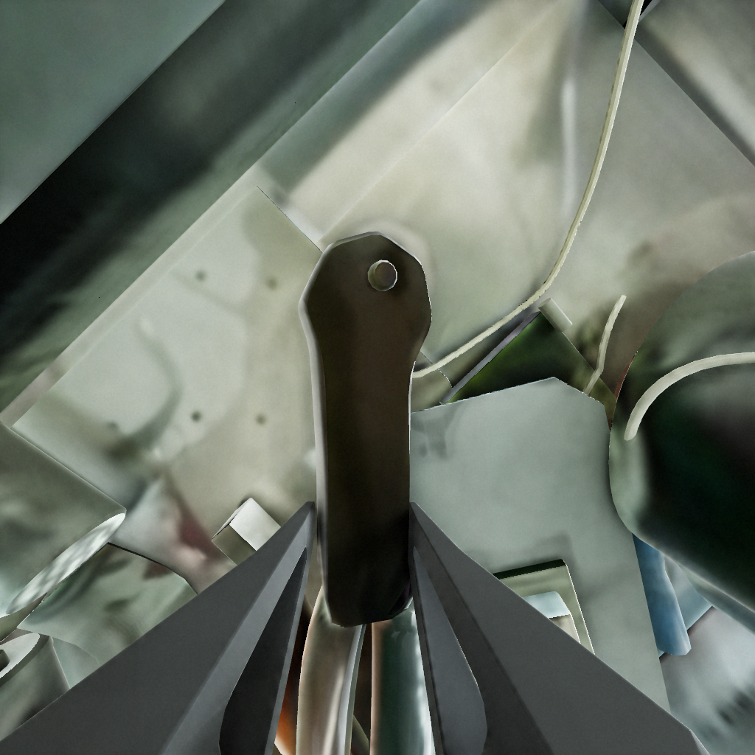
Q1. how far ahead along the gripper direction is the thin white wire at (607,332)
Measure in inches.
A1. 1.1 inches.

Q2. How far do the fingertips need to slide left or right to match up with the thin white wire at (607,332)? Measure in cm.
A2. Right: 10.9 centimetres.

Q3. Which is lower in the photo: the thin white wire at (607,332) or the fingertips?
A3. The fingertips.

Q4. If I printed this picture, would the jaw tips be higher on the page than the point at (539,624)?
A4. Yes.

